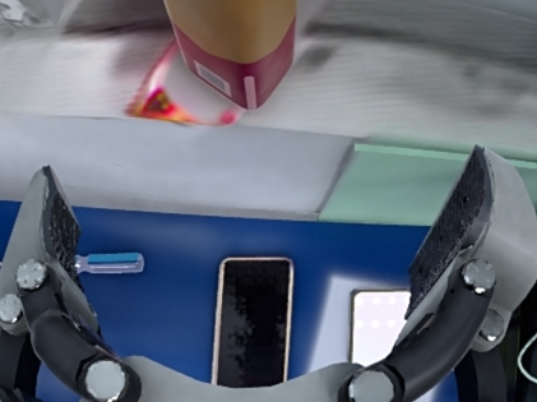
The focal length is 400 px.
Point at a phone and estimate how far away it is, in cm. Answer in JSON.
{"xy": [251, 294], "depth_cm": 43.2}
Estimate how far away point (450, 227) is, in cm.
9.8
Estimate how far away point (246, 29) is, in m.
0.167
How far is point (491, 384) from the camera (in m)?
0.073
